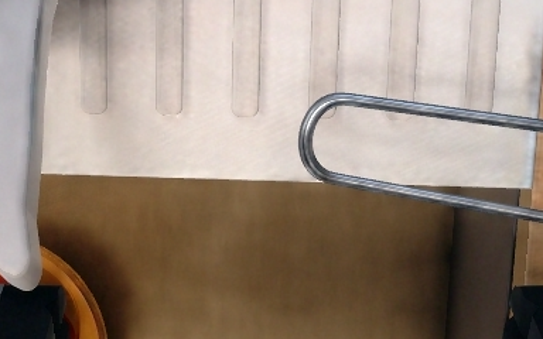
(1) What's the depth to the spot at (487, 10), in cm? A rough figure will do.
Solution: 21 cm
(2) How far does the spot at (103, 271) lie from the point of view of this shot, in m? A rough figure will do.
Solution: 0.33 m
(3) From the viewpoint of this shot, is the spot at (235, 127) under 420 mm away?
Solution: yes
